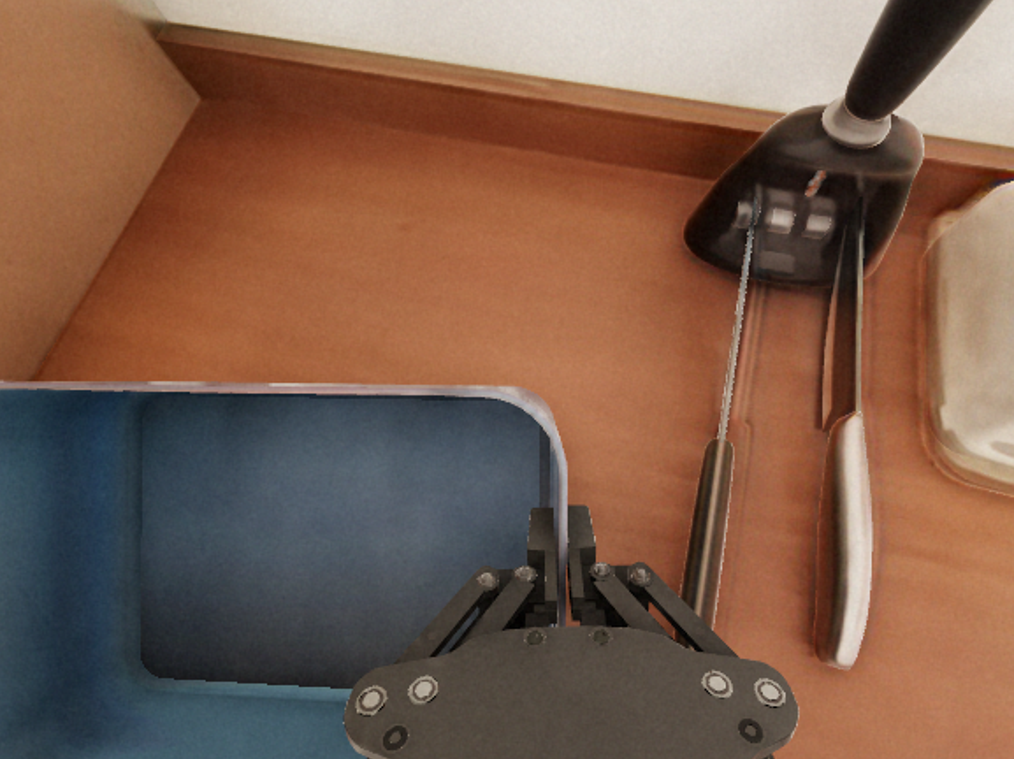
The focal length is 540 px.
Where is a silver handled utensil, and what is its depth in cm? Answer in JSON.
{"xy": [851, 533], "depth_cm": 25.4}
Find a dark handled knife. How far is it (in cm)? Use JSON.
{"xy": [705, 601], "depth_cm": 24.7}
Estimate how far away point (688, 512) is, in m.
0.300
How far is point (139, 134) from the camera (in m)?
0.379
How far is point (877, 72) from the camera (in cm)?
21.4
